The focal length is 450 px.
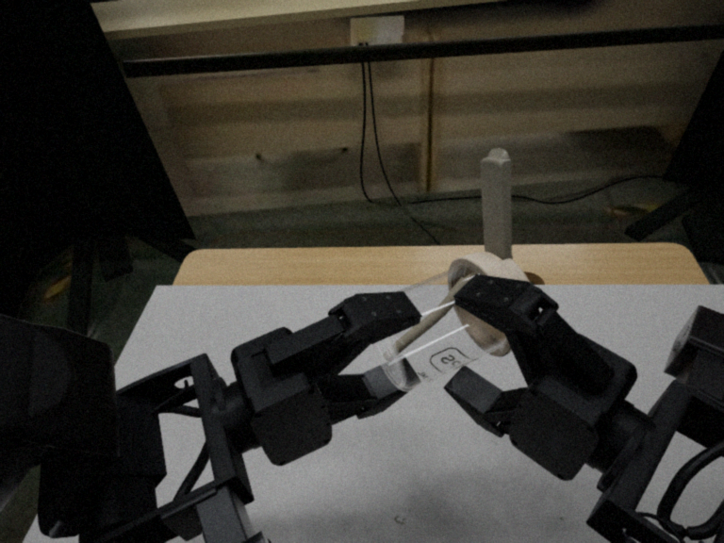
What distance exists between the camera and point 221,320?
62.1cm

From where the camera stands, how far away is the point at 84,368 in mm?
244

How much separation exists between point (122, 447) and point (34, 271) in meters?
1.815

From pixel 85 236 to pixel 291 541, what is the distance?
153.4 centimetres

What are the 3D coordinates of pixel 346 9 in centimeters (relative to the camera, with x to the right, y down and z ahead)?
(-3.9, -65.9, 113.0)

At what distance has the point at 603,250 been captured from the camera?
0.690m

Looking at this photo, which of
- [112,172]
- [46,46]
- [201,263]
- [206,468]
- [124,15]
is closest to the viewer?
[206,468]

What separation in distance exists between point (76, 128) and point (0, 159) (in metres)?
0.291

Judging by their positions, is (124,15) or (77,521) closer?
(77,521)

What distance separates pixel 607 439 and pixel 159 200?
4.767 feet

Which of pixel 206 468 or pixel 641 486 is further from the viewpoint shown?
pixel 206 468

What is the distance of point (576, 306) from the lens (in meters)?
0.593

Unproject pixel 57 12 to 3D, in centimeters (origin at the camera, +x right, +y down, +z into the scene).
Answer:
(-70.8, -60.3, 104.5)

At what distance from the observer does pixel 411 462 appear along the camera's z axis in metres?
0.468

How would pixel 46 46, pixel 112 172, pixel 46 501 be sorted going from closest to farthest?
pixel 46 501 → pixel 46 46 → pixel 112 172

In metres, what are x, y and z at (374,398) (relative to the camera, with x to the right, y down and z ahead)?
(0.010, 0.098, 0.345)

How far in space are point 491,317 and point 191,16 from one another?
1250 mm

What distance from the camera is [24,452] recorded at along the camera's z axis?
0.677 feet

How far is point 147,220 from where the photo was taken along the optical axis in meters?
1.486

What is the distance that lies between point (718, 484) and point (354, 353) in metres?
0.404

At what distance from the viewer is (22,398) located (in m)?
0.205

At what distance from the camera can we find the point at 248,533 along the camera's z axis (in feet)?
0.803

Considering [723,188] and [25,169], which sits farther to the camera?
[723,188]
